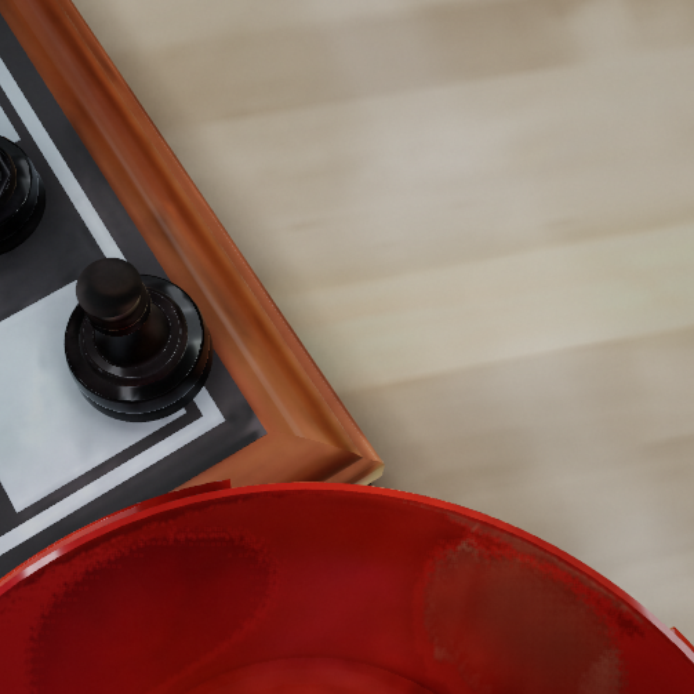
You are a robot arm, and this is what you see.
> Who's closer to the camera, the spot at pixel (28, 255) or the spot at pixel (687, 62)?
spot at pixel (28, 255)
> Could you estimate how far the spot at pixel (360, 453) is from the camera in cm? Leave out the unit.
21.0
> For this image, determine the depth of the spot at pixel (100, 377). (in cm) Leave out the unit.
19.6
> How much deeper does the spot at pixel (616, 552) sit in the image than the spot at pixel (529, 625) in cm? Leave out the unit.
5.3
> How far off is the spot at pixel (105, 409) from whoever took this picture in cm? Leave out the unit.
20.2
